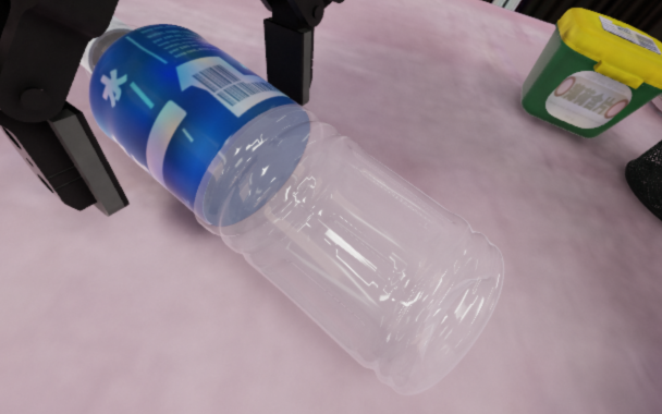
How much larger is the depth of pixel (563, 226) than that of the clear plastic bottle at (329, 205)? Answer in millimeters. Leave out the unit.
104

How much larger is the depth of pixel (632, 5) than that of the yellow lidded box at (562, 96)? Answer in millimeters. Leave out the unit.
366

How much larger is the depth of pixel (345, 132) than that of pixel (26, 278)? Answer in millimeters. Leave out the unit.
84

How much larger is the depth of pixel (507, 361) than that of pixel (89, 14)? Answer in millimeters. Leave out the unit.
80

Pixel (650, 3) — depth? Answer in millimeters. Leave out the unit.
604

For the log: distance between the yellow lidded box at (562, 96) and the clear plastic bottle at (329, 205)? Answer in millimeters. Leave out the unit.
258

